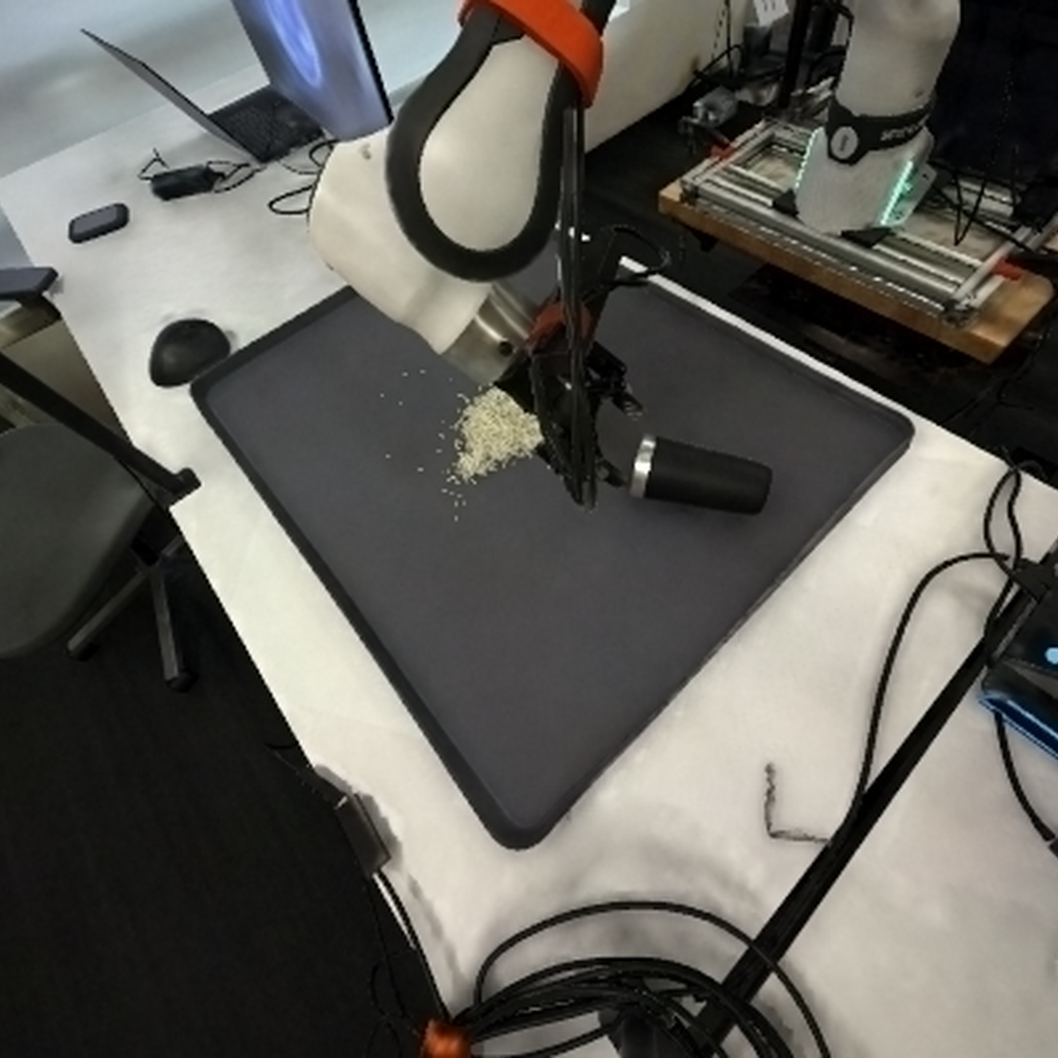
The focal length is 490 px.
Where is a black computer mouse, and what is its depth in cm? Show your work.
Location: (178, 350)
Opposite edges: (148, 375), (219, 325)
Apparent size = √((219 − 148)² + (375 − 325)²) = 87 px
Physical size ≈ 12.8 cm
Depth = focal length × physical size / apparent size = 490 × 12.8 / 87 = 72.1 cm
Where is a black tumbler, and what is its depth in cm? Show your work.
Location: (710, 472)
Opposite edges: (635, 462), (769, 496)
Apparent size = √((769 − 635)² + (496 − 462)²) = 138 px
Physical size ≈ 14.3 cm
Depth = focal length × physical size / apparent size = 490 × 14.3 / 138 = 50.8 cm
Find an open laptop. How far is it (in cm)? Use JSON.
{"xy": [231, 120], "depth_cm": 119.5}
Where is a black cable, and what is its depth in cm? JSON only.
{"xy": [477, 1014], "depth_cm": 37.0}
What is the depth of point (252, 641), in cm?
55.8
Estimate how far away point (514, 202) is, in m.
0.274
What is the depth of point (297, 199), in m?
1.013
